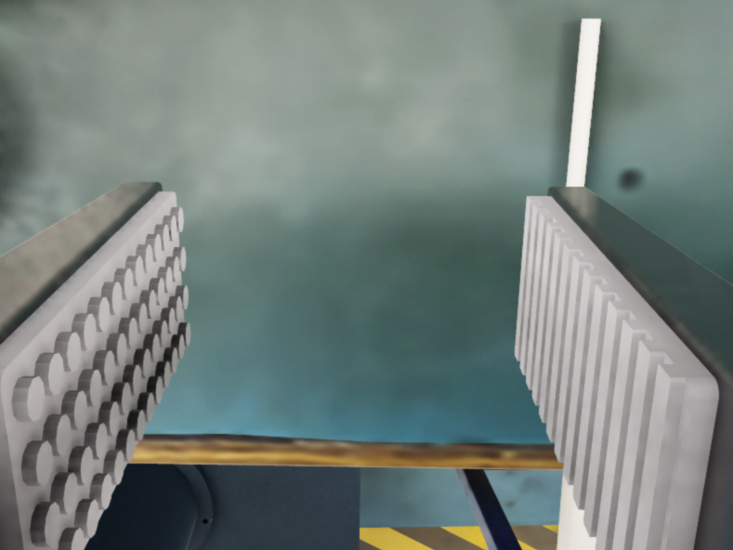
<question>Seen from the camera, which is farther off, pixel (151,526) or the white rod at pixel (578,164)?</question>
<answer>pixel (151,526)</answer>
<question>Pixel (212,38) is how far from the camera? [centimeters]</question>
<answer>24.3</answer>
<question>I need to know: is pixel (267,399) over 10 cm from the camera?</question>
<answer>yes</answer>
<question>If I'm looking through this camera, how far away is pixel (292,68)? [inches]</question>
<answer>9.7</answer>
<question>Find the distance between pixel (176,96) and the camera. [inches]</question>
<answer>9.8</answer>
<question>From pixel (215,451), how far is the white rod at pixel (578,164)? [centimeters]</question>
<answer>15.4</answer>
